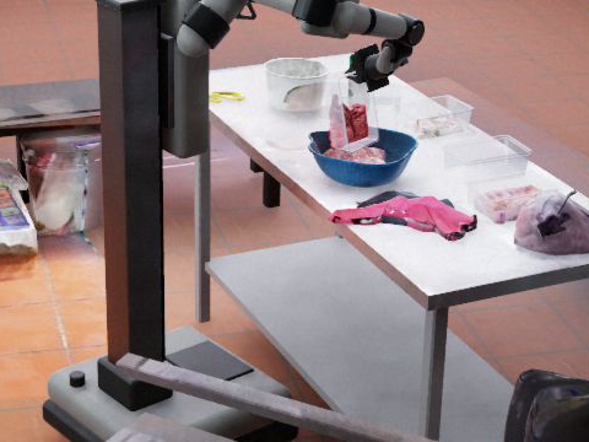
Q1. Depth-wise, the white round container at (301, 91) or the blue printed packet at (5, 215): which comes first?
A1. white round container

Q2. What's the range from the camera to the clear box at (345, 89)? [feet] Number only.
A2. 12.2

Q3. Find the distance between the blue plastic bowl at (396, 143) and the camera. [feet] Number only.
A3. 12.3

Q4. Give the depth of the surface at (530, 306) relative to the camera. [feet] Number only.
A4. 15.6

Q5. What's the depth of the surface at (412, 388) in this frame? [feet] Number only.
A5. 12.7

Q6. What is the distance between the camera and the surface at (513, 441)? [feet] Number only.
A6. 10.0

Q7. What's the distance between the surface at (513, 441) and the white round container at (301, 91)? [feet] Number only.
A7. 4.3

